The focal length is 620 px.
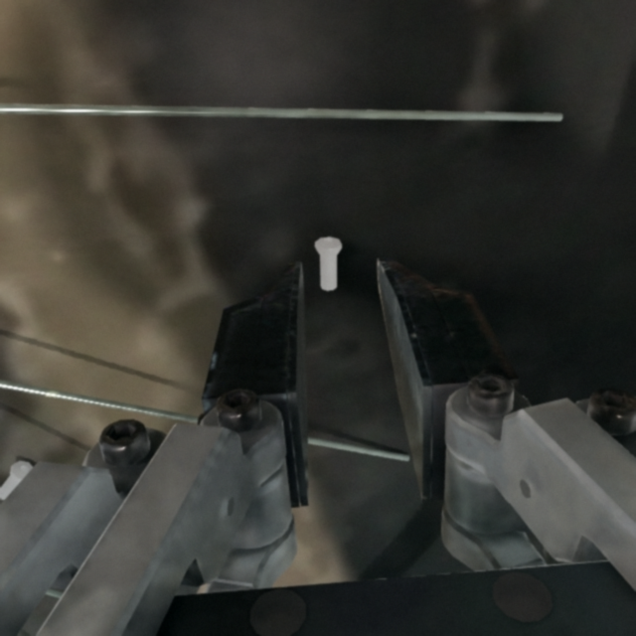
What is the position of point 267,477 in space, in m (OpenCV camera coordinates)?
(-0.006, 0.019, 0.073)

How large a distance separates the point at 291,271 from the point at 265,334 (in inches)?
1.31

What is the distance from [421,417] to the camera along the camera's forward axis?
0.085 m

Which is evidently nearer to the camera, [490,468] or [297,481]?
[490,468]

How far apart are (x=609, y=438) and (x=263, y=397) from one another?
0.137 feet

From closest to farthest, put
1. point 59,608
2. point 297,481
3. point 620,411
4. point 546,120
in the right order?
1. point 59,608
2. point 620,411
3. point 297,481
4. point 546,120

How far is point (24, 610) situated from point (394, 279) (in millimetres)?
81

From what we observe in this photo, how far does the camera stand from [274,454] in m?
0.073

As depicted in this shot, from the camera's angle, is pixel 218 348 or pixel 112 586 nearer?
pixel 112 586

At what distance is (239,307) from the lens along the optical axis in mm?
104

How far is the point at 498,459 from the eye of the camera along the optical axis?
0.223ft

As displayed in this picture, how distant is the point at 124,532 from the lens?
0.168 feet

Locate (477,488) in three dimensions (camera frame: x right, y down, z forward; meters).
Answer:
(0.019, 0.020, 0.075)

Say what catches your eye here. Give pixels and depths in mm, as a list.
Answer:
- spoke nipple (328, 258): 141 mm

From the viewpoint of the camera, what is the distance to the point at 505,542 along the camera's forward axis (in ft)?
0.252

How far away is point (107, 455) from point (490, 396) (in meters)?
0.043

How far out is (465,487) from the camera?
7.6 centimetres

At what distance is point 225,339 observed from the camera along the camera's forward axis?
9.5 centimetres
